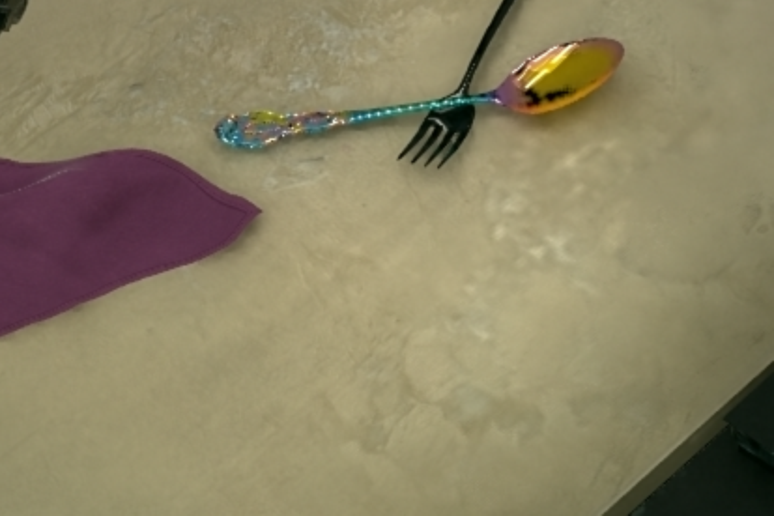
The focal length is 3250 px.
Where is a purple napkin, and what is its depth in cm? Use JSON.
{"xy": [150, 212], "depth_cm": 156.4}
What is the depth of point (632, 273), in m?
1.524
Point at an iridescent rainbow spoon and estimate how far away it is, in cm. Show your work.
Pixel: (520, 92)
Edge pixels: (230, 146), (618, 64)
Size in the image = √((618 - 230)² + (146 - 64)²) = 397 px
Real size ≈ 19.4 cm
Distance = focal length · real size / size in the image = 3250 · 19.4 / 397 = 158.8 cm
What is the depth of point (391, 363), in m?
1.494
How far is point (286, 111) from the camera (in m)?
1.607
